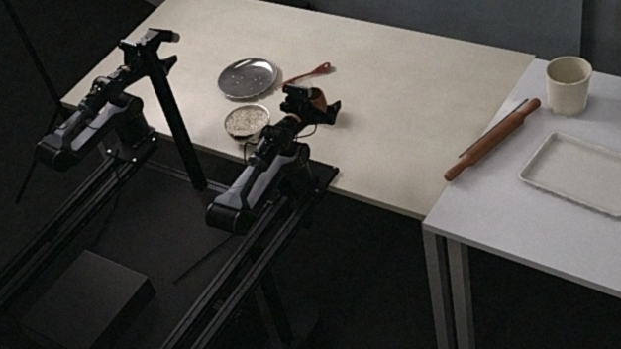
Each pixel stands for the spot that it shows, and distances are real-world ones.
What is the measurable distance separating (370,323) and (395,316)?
8.7 centimetres

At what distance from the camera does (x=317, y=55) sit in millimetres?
2740

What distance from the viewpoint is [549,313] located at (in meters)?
2.784

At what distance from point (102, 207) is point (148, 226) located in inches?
7.28

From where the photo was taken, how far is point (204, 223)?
234.0 cm

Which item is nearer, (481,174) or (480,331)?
(481,174)

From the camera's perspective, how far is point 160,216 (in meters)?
2.390

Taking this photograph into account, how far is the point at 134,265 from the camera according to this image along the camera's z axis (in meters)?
2.279

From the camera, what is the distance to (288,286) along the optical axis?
3058mm

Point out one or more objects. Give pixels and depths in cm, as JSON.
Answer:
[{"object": "cream tub", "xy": [572, 73], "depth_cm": 233.3}, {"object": "silver metal plate", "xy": [248, 77], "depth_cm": 272.1}, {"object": "wooden rolling pin", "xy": [504, 129], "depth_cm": 227.3}, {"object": "white tray", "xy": [579, 181], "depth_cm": 214.2}]

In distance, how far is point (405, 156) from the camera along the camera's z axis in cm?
234.5

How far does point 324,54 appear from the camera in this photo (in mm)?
2737

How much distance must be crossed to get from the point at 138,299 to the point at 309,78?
0.918 metres

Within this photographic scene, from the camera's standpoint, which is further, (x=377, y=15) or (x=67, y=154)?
(x=377, y=15)

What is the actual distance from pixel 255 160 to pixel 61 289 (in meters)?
0.609

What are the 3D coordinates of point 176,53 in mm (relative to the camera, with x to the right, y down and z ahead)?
(-456, -414, 2892)

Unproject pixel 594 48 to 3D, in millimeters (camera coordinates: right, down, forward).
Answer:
(946, -421, 2847)

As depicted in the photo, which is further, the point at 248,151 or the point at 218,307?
the point at 248,151
